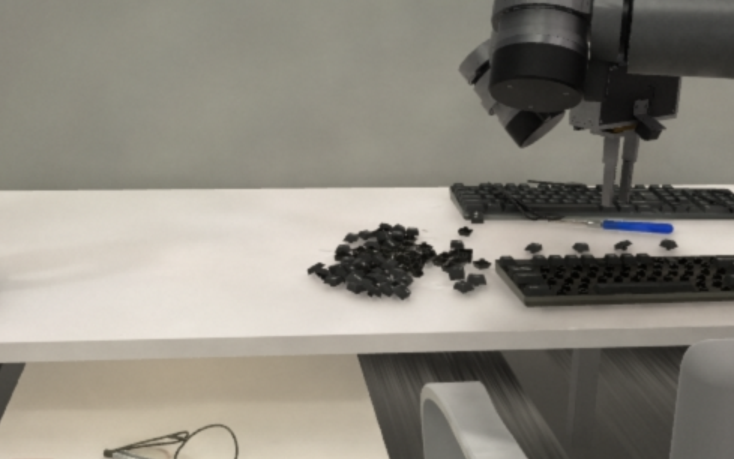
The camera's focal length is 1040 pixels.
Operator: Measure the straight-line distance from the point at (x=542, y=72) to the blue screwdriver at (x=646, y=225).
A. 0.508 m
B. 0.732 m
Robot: B
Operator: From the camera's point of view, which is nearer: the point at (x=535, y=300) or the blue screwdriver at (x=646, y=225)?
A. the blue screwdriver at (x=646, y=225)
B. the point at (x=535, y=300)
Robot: B
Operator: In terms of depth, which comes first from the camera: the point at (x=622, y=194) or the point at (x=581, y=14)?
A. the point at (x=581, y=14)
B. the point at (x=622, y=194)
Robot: A
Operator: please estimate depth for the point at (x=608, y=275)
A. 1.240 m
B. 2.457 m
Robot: A
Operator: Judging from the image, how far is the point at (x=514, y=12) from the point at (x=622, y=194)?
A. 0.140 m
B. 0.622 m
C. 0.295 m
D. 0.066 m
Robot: B
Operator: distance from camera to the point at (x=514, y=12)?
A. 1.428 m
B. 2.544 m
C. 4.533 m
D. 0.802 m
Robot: D
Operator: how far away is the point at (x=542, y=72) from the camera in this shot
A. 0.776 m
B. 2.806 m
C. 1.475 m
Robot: A
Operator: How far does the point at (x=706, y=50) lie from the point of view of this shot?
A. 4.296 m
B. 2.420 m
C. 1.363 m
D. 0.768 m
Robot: D
